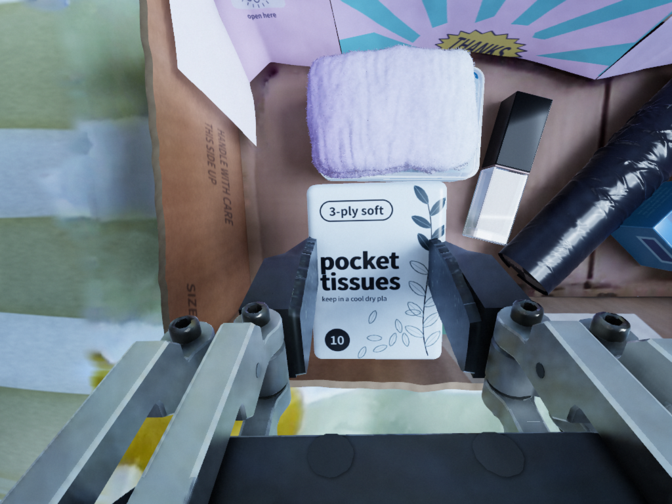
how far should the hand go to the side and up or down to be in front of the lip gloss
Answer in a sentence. The lateral and vertical move bringing the gripper in line with the lip gloss is 8.0 centimetres to the right and 1.3 centimetres up.
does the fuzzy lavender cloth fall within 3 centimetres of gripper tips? No
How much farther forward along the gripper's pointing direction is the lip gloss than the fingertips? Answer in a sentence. The approach depth from the fingertips to the lip gloss is about 7.4 centimetres.
